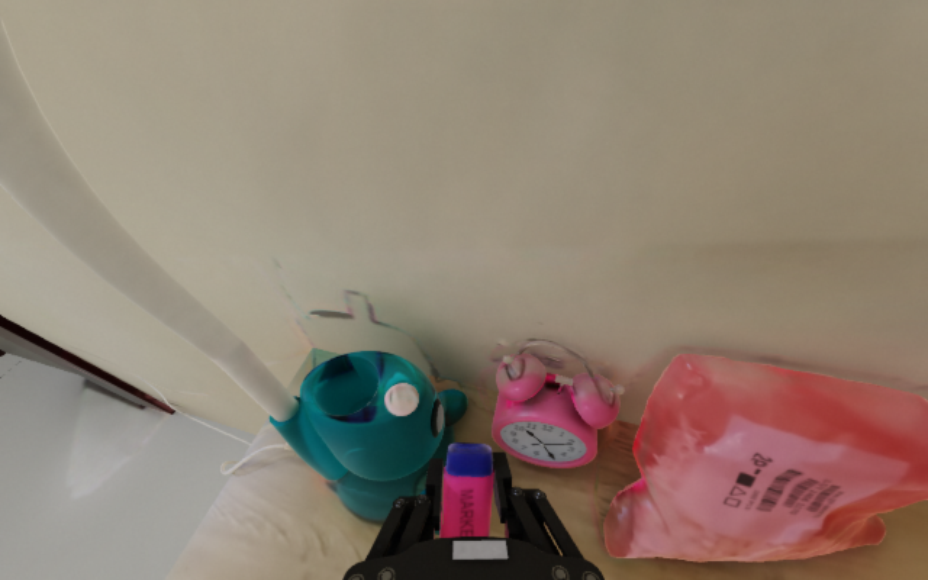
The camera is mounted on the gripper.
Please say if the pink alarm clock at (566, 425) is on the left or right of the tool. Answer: right
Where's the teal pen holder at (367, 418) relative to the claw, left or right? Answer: left
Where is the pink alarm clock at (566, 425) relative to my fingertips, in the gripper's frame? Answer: right: 7.4 cm, down: 1.1 cm, forward: 5.6 cm
